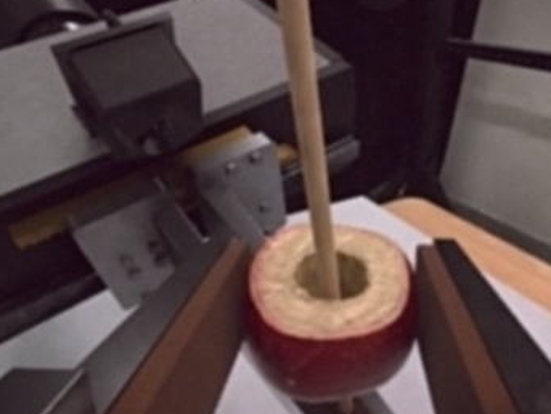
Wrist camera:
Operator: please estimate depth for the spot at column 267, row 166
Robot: About 145 mm from the camera.
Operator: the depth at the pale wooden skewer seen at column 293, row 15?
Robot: Somewhere near 42 mm.
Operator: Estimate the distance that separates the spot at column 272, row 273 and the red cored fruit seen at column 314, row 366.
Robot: ~16 mm
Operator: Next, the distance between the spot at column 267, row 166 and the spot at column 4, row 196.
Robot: About 68 mm apart.
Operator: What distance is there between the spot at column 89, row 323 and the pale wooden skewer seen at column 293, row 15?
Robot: 404 mm
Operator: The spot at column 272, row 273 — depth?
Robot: The camera is 73 mm from the spot at column 272, row 273.
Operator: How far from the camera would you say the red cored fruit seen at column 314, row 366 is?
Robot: 64 mm from the camera.
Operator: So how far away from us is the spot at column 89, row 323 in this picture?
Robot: 399 mm, roughly.
